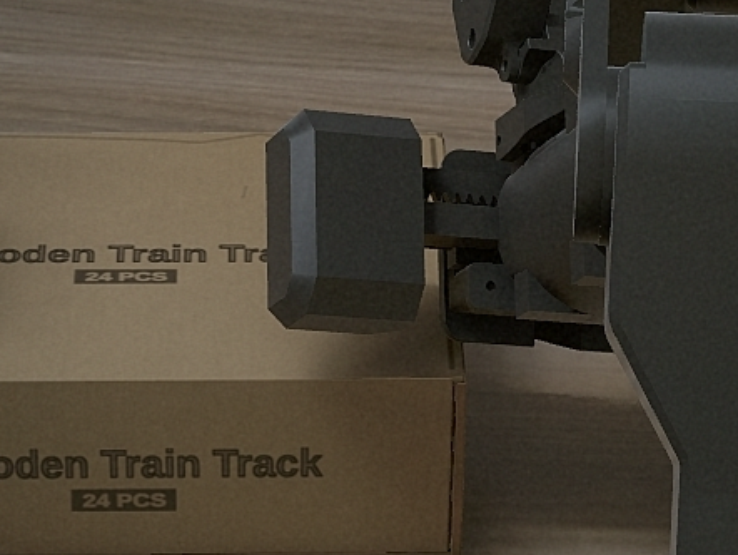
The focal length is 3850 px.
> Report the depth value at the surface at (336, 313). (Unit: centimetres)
111.1 cm
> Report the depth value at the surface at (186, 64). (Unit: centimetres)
144.5 cm
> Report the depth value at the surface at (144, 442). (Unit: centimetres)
115.5 cm
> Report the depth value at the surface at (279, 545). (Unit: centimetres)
117.7 cm
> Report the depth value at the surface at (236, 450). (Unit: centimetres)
115.8 cm
